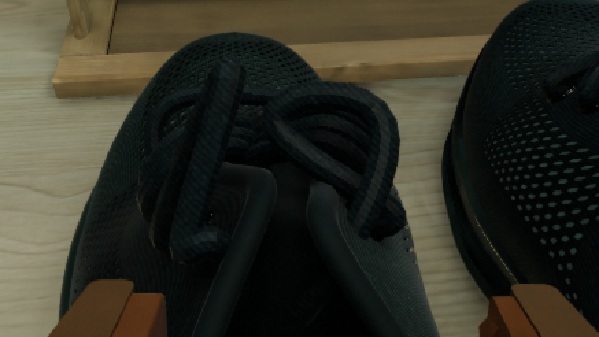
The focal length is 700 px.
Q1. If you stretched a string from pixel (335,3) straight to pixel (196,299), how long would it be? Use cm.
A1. 27.9 cm.

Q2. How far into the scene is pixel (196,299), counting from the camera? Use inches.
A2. 4.2 in.

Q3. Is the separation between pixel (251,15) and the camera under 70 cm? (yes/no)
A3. Yes.

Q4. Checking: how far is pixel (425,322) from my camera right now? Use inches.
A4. 4.6 in.

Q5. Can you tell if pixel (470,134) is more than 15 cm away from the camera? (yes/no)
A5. Yes.

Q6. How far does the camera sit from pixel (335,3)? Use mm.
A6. 364 mm.

